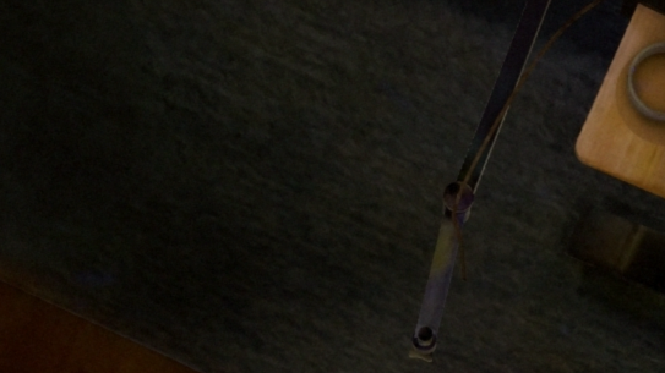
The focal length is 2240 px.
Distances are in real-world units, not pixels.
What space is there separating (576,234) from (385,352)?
31.9 centimetres

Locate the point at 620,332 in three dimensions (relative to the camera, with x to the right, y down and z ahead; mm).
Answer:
(409, 207, 3186)

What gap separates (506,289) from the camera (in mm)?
3208

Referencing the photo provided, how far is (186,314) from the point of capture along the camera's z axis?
3.218m

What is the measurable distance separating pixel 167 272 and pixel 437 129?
0.445 metres

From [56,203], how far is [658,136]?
109.5 cm

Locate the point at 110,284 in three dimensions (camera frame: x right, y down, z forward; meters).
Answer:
(-0.320, 0.141, 3.233)

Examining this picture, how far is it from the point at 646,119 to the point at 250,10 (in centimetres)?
97.5

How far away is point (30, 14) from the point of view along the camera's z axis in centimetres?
333.5

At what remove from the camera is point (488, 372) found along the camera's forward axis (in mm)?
3181

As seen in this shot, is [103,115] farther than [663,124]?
Yes

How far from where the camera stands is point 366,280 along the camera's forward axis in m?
3.219

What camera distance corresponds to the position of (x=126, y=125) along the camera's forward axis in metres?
3.288

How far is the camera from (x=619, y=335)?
3185 millimetres

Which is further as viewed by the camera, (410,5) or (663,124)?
(410,5)

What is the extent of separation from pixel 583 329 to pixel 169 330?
0.591 meters

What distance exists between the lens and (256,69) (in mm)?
3300

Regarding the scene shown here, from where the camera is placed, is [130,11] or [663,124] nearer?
[663,124]

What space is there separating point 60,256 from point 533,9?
1233 millimetres

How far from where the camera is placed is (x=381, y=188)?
127.94 inches

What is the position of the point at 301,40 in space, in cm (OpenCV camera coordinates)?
(-4.5, -21.5, 330.7)
